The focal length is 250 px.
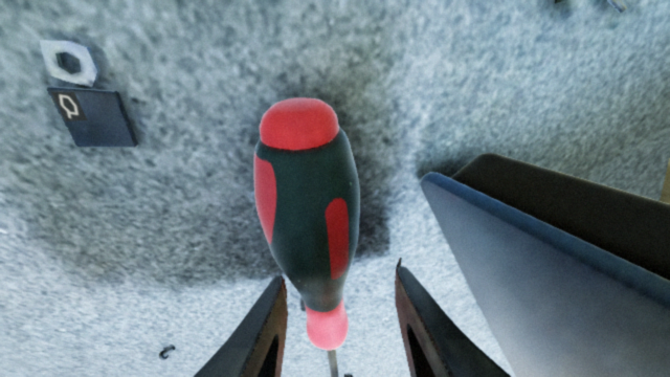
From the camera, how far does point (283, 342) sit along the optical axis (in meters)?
0.09

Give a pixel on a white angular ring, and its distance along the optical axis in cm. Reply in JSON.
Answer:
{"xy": [73, 48], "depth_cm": 5.7}

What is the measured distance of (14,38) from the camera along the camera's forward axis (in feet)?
0.19

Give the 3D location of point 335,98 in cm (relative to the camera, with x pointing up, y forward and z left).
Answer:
(2.6, 7.3, 0.0)

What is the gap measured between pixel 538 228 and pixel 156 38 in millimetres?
97

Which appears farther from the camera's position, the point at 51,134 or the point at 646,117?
the point at 646,117

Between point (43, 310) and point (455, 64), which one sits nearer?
point (455, 64)

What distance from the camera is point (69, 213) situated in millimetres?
81

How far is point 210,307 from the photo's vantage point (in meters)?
0.12

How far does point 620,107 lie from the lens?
89 millimetres

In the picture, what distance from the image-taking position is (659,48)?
0.08 meters

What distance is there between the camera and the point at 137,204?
83mm

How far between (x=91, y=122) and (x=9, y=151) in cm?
2.7

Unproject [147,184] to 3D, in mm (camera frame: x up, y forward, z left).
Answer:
(1, 79, 60)

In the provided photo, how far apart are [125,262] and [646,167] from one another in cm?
21.6

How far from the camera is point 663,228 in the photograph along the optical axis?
0.04 meters

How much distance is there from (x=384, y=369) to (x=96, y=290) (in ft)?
0.57
